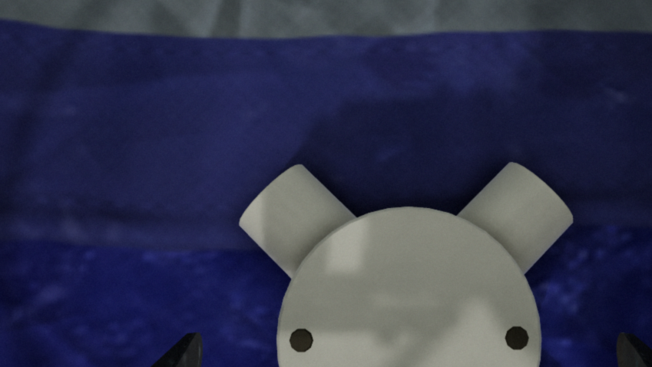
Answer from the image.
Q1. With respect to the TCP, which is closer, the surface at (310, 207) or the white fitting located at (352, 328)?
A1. The white fitting located at (352, 328) — that one's closer.

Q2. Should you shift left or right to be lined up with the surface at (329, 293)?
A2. Left!

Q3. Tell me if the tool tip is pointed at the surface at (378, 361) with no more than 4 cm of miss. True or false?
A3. True.

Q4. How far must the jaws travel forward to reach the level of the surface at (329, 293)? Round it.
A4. Still 2 cm.

